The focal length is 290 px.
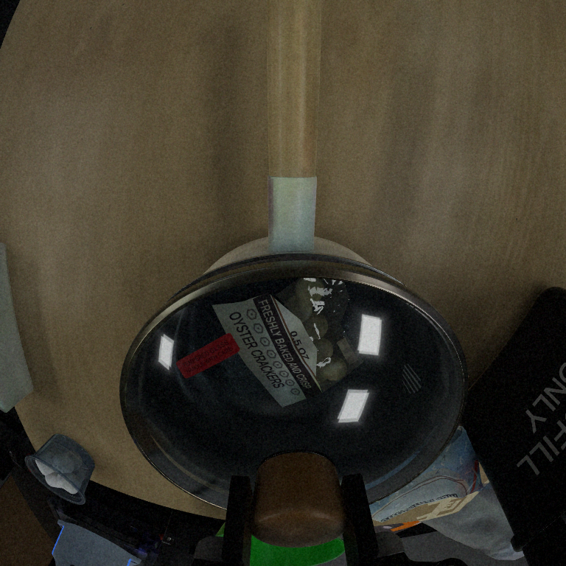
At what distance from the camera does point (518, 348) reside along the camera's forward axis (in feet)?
0.621

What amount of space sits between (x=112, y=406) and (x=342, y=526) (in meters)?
0.262

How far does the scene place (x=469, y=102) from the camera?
156 mm

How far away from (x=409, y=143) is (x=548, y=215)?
6.33 inches

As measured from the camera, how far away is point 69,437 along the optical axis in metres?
0.266

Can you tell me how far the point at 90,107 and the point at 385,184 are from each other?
228 mm

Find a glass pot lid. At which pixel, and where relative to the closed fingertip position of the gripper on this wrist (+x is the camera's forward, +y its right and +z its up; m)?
(280, 336), offset (-0.006, -0.007, 0.064)

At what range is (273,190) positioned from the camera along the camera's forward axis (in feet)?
0.356

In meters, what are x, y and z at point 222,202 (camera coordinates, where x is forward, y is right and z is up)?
(0.183, -0.040, 0.053)

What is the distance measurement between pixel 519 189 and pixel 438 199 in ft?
0.284

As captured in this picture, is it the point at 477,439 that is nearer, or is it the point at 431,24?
the point at 431,24

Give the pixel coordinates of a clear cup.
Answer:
[75,472]

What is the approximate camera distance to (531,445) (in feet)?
0.420

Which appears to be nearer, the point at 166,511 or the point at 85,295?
the point at 85,295

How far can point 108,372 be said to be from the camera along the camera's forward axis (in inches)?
8.95

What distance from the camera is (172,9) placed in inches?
5.29

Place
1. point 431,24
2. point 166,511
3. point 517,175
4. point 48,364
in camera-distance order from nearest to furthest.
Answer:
1. point 431,24
2. point 517,175
3. point 48,364
4. point 166,511

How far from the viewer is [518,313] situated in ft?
0.685

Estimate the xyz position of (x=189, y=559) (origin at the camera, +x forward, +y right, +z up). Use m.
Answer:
(0.432, -0.221, -0.656)
